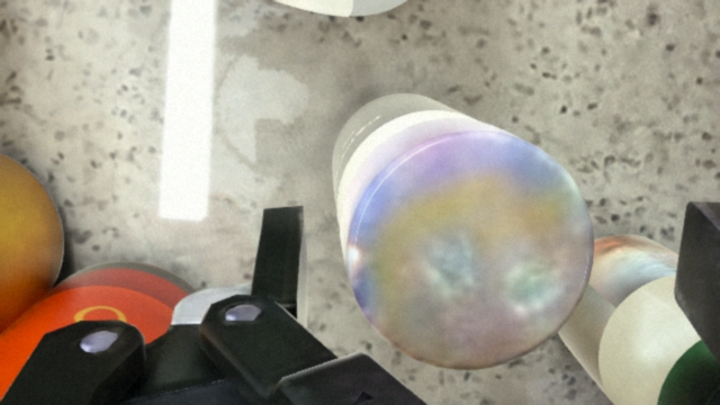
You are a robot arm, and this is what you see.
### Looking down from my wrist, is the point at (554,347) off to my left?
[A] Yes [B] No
B

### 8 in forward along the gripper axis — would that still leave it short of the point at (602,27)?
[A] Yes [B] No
B

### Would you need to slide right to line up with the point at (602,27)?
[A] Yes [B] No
A

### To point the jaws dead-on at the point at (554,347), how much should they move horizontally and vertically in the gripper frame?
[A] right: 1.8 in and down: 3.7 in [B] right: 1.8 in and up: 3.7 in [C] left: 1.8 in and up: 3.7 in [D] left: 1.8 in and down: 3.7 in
A

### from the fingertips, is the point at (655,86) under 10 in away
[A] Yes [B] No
A

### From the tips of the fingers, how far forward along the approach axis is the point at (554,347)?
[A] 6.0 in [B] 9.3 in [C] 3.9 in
C

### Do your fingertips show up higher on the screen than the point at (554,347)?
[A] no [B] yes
B

